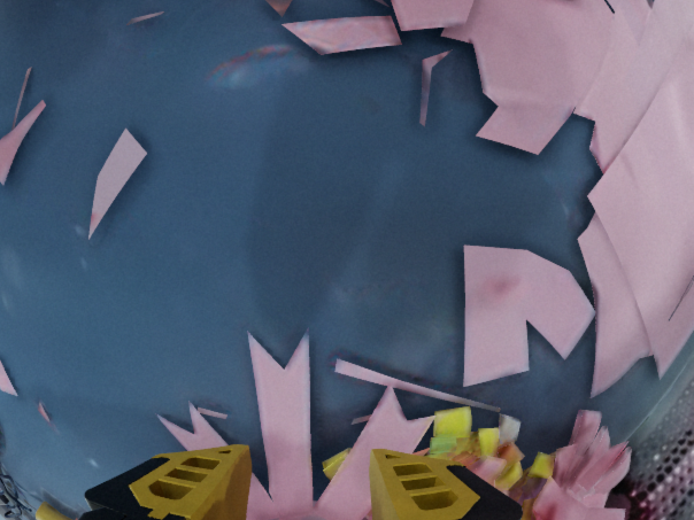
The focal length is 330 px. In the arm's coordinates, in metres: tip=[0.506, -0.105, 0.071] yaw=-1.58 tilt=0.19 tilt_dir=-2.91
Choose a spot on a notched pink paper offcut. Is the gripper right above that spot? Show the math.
Notched pink paper offcut: pixel (496, 299)
Going straight down, the gripper lands at: (309, 415)
Gap right in the picture: about 0.082 m
Gap up in the picture: about 0.054 m
Picture right, in the arm's axes = (cos(yaw), sin(yaw)) = (cos(-1.58), sin(-1.58)) = (-0.009, -1.000)
Picture up, in the arm's axes = (-sin(yaw), cos(yaw)) = (1.000, -0.009)
Move = gap right * picture right + gap up * picture up = 0.082 * (-0.009, -1.000) + 0.054 * (1.000, -0.009) = (0.053, -0.082) m
Goal = tip + move = (0.506, -0.105) + (0.053, -0.082) = (0.559, -0.187) m
Length of the move = sqrt(0.053^2 + (-0.082)^2) = 0.098 m
Lined up (within 0.02 m)? 0.098 >= 0.02, so no
